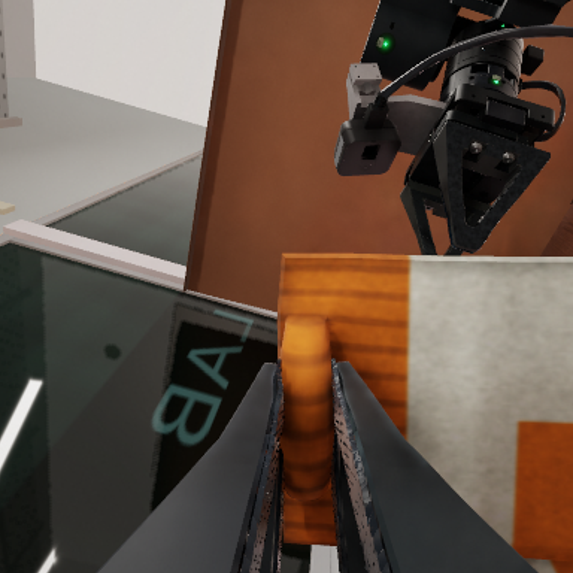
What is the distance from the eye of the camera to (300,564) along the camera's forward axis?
22.31 inches

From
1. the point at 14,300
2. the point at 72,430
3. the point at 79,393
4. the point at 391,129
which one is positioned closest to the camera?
the point at 391,129

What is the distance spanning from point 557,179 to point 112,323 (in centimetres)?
99.9

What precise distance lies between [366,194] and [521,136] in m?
0.601

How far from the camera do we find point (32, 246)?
108.2 centimetres

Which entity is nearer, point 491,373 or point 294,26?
point 491,373

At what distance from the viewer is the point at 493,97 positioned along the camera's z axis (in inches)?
9.42

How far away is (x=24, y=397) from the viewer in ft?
2.261

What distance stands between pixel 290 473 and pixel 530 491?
66 mm

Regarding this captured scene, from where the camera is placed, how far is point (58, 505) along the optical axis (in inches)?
22.04

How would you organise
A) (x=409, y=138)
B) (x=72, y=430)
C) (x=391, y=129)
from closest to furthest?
1. (x=391, y=129)
2. (x=409, y=138)
3. (x=72, y=430)

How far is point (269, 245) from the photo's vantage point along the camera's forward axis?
91.8cm

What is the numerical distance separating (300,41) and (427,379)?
76.3cm

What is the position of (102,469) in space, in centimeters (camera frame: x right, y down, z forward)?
(-27.9, 27.6, 61.6)

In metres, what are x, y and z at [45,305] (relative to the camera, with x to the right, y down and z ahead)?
(-0.543, 0.040, 0.903)

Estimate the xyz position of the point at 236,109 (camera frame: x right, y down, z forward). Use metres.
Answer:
(-0.099, -0.353, 0.771)

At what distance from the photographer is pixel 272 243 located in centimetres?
91.5

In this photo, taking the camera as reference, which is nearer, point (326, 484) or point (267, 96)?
point (326, 484)

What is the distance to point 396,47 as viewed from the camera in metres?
0.293

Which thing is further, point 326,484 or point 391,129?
point 391,129

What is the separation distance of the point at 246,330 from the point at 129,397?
1.103ft

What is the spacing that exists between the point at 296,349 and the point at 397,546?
4.9cm

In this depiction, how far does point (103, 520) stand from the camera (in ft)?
1.827
